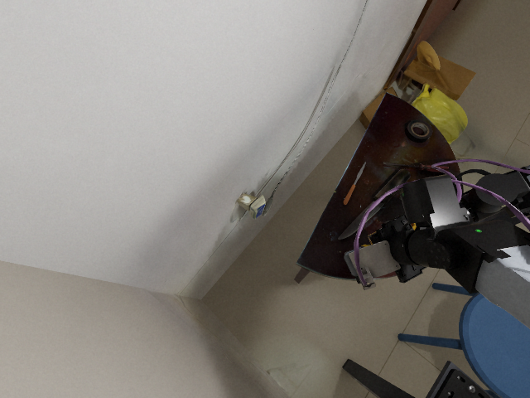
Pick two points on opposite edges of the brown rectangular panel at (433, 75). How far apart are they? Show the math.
Actual size ≈ 32.4 cm
Endpoints: (405, 70), (470, 82)
Size in pixels = √((470 − 405)² + (82 − 70)²) = 66 px
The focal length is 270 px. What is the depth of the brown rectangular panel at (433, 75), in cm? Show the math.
Distance from the camera = focal length × actual size / size in pixels = 270 × 32.4 / 66 = 132.5 cm
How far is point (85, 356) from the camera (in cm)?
27.8
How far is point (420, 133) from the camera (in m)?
0.719
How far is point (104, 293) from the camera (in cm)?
43.4
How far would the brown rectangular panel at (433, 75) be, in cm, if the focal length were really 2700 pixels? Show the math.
Distance from the camera = focal length × actual size / size in pixels = 2700 × 32.4 / 66 = 1325.5 cm
